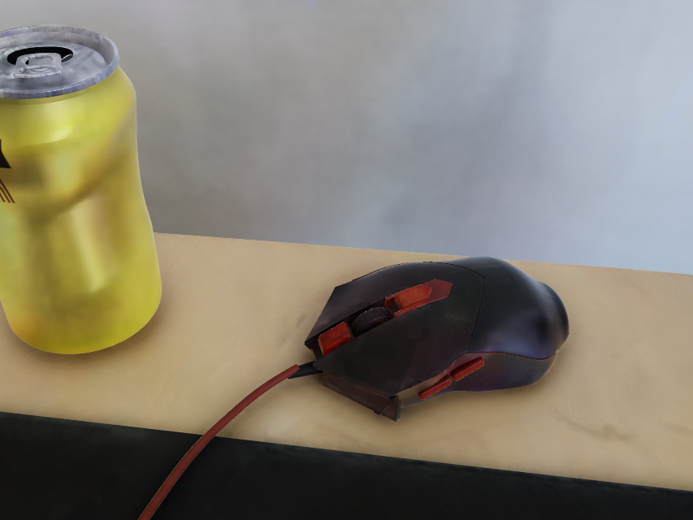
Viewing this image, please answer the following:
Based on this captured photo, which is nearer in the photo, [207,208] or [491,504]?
[491,504]

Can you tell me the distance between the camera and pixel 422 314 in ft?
0.948

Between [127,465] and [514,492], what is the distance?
0.142m

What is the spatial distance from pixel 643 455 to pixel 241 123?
0.518m

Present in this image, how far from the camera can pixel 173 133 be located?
2.335ft

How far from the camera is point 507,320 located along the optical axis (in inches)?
11.50

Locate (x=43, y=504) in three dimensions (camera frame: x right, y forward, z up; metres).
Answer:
(-0.105, 0.247, -0.085)

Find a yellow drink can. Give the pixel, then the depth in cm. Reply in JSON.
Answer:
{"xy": [91, 248], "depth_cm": 27.5}

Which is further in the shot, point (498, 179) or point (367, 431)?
point (498, 179)

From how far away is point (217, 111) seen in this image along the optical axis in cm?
69.4

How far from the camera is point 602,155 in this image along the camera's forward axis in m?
0.701

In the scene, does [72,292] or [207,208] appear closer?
[72,292]

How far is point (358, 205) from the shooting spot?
29.71 inches

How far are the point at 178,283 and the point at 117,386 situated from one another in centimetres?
6.6

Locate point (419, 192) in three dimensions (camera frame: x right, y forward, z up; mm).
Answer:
(76, 740, 70)

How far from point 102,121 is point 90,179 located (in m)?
0.028

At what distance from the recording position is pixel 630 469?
0.278m

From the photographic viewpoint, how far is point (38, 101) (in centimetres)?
23.3

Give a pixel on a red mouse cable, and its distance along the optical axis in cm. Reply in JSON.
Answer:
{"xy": [149, 509], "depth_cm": 24.4}
